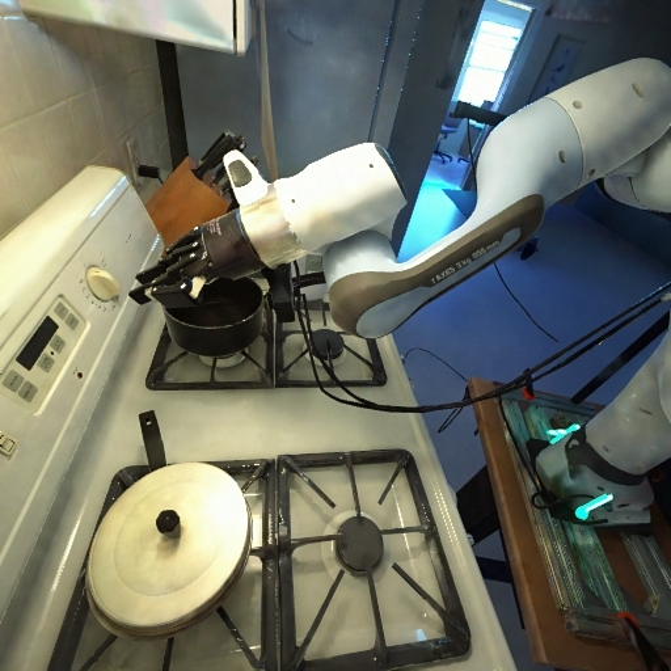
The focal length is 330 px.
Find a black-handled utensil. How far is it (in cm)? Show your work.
Position in the image: (223, 150)
Edge pixels: (195, 176), (234, 137)
Size in pixels = √((234 - 195)² + (176 - 137)²) = 55 px
Physical size ≈ 12.5 cm
Depth = focal length × physical size / size in pixels = 330 × 12.5 / 55 = 75.0 cm
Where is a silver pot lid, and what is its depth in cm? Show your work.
Position in the image: (180, 569)
Edge pixels: (119, 496), (218, 596)
Size in pixels = √((218 - 119)² + (596 - 496)²) = 141 px
Physical size ≈ 15.2 cm
Depth = focal length × physical size / size in pixels = 330 × 15.2 / 141 = 35.6 cm
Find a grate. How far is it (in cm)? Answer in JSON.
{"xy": [265, 475], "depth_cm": 51.1}
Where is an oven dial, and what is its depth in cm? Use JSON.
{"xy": [98, 286], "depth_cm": 47.7}
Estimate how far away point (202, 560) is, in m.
0.335
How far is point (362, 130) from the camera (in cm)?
131.3
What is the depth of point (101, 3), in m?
0.482
